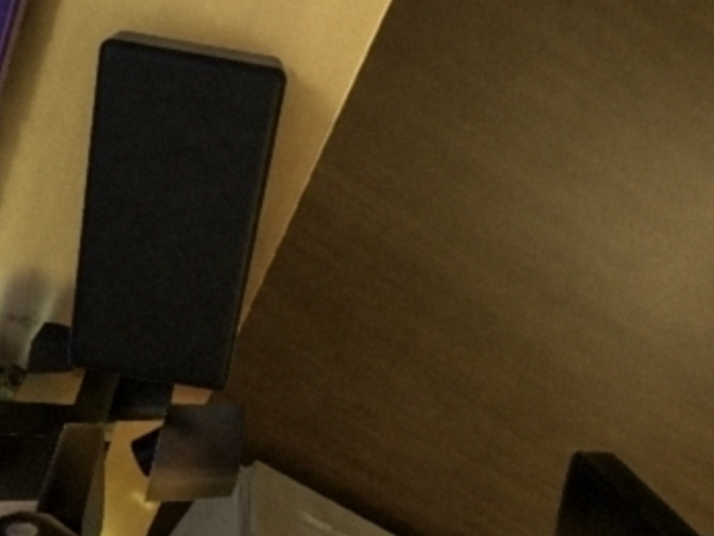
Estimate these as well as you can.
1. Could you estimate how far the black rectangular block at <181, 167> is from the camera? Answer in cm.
~34.7 centimetres.
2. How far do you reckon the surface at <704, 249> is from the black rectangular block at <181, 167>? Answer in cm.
~104.4 centimetres.
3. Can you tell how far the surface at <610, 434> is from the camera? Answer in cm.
~133.4 centimetres.
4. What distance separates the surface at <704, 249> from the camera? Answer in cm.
~125.0 centimetres.
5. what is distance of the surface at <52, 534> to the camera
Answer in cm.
~10.3 centimetres.
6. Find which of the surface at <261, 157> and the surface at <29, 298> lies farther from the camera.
The surface at <29, 298>.
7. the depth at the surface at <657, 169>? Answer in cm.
~120.6 centimetres.
